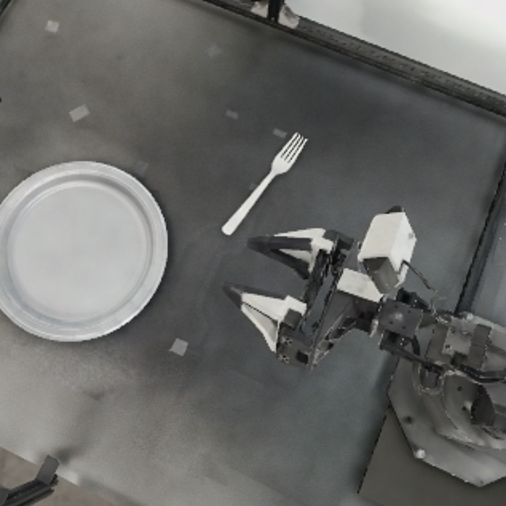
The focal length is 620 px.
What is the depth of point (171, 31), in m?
1.013
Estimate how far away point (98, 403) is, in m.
0.849
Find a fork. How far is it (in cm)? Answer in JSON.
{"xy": [281, 166], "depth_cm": 93.8}
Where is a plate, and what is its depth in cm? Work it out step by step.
Pixel: (64, 217)
Opposite edges: (75, 161), (75, 341)
Apparent size = 341 - 161 = 180 px
Actual size ≈ 26.3 cm
Depth = focal length · actual size / apparent size = 620 · 26.3 / 180 = 90.6 cm
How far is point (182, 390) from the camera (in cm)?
85.1
